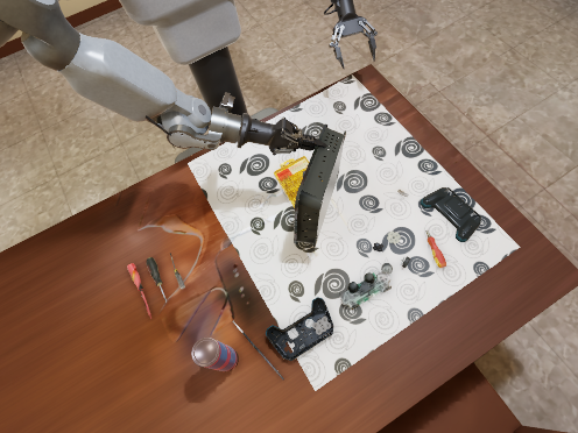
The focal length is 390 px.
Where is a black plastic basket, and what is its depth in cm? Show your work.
Position in the image: (325, 165)
Edge pixels: (299, 242), (335, 130)
Apparent span = √((335 − 299)² + (242 − 130)²) = 118 px
Actual span ≈ 27.5 cm
Distance = focal length × actual span / apparent span = 390 × 27.5 / 118 = 90.9 cm
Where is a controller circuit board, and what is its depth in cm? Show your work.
Position in the image: (353, 292)
Edge pixels: (342, 301), (388, 275)
Apparent span = √((388 − 342)² + (301 − 275)²) = 53 px
Actual span ≈ 12.7 cm
Distance = focal length × actual span / apparent span = 390 × 12.7 / 53 = 93.5 cm
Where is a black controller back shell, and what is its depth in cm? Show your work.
Position in the image: (449, 208)
Edge pixels: (432, 192), (474, 232)
Apparent span = √((474 − 432)² + (232 − 192)²) = 58 px
Actual span ≈ 14.4 cm
Distance = focal length × actual span / apparent span = 390 × 14.4 / 58 = 96.8 cm
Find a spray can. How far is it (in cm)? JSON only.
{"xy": [211, 354], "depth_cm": 74.1}
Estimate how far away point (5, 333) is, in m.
0.961
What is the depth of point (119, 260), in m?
1.032
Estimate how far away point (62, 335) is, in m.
0.948
